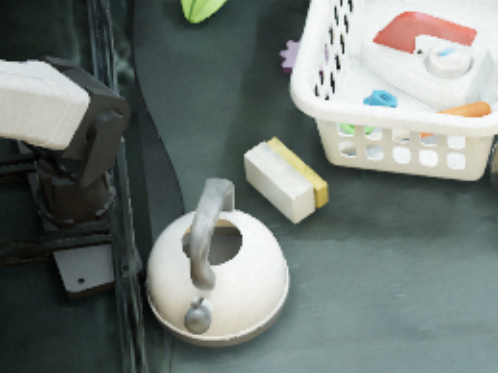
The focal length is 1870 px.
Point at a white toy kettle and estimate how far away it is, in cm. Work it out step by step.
Location: (237, 283)
Opposite edges: (155, 318), (268, 228)
Size in the image = sqrt((268 - 155)^2 + (318 - 228)^2) = 144 px
Physical size ≈ 12.3 cm
Distance from the camera = focal length * physical size / size in the image = 1870 * 12.3 / 144 = 159.7 cm
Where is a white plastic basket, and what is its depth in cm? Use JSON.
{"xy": [450, 150], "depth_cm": 165.7}
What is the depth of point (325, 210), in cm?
168.6
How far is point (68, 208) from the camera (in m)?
1.64
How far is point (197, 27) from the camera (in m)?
1.82
